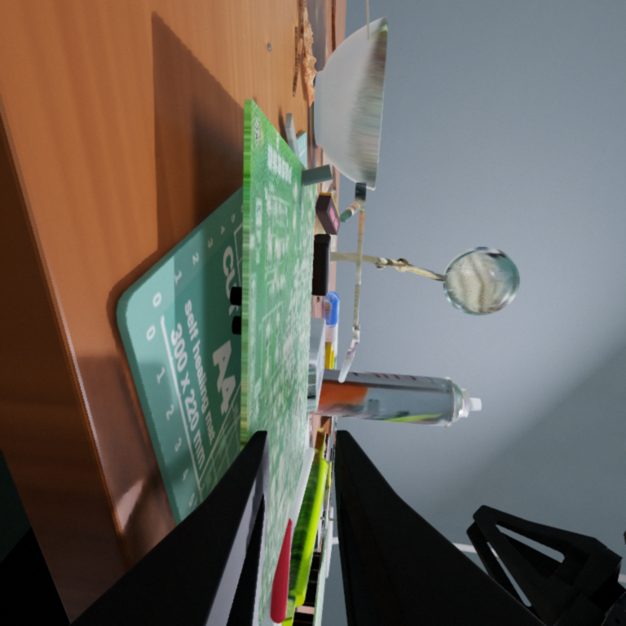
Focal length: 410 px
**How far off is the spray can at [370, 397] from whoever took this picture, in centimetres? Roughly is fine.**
about 38 centimetres

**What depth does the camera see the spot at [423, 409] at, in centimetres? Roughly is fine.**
about 37 centimetres

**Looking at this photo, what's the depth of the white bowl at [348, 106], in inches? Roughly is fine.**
about 10 inches

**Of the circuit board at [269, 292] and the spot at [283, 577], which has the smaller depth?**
the circuit board at [269, 292]

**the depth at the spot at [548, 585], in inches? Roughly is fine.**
about 10 inches

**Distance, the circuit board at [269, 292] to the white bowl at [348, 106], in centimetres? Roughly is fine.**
about 20 centimetres

